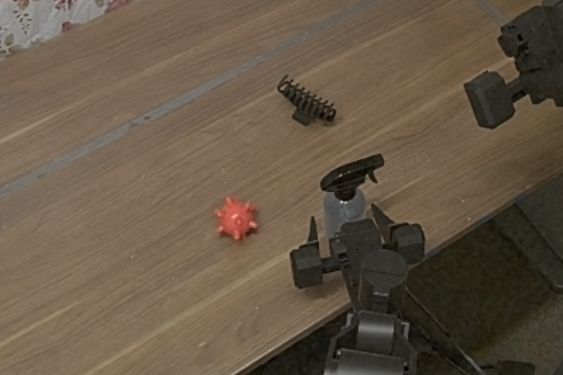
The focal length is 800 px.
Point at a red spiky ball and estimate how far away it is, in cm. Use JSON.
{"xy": [238, 223], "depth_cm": 117.5}
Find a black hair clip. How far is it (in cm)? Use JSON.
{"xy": [304, 112], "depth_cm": 134.7}
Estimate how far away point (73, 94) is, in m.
1.411
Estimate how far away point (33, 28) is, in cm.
147.3
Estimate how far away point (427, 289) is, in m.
2.089
